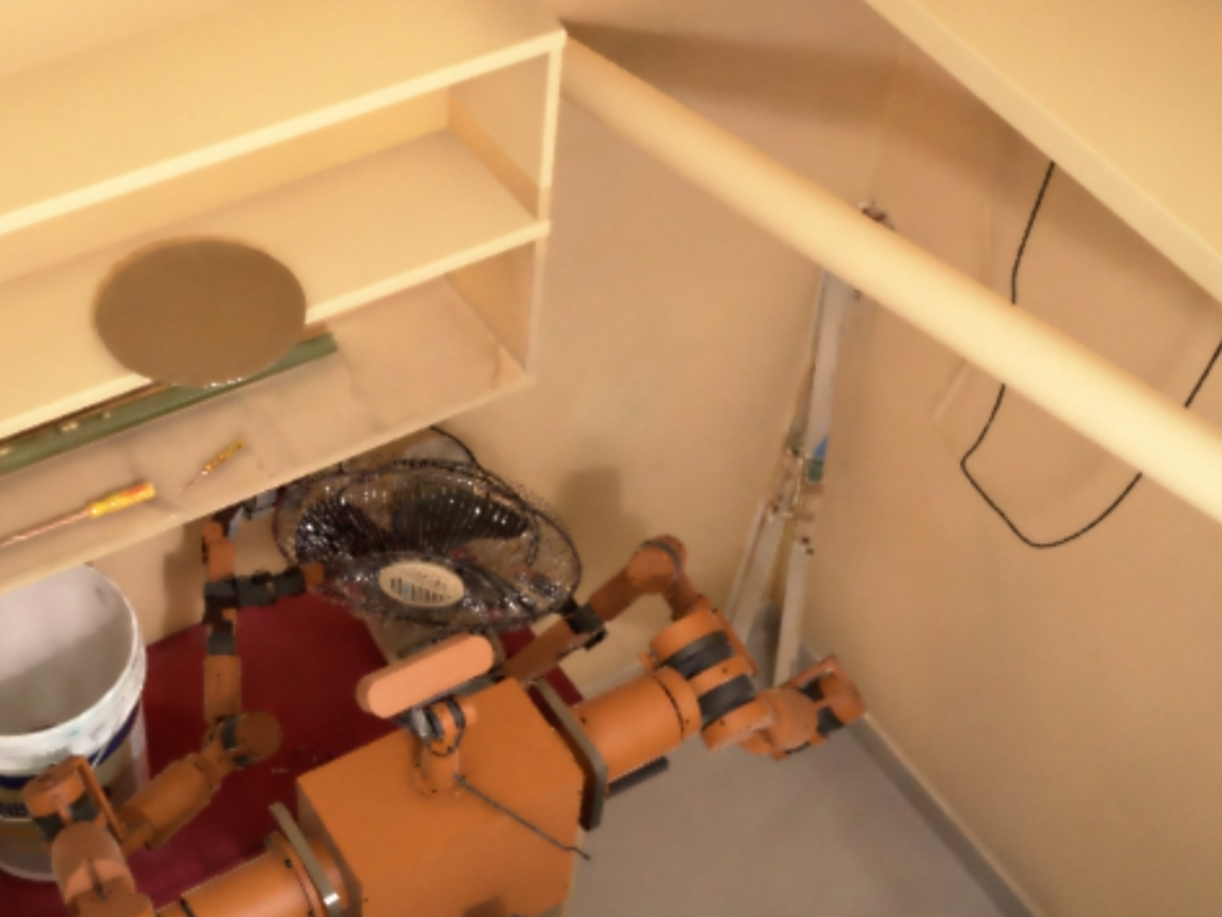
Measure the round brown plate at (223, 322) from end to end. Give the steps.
True size: about 25.4 cm
Edges: (96, 313), (304, 313)
Size in the image = 304 - 96 = 208 px
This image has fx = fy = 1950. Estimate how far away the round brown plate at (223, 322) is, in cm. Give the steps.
Distance = focal length * true size / size in the image = 1950 * 25.4 / 208 = 238.1 cm
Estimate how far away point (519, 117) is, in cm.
245.9
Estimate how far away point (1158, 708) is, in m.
3.10
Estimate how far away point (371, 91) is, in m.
2.22
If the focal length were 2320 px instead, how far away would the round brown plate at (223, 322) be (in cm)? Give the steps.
Distance = focal length * true size / size in the image = 2320 * 25.4 / 208 = 283.3 cm
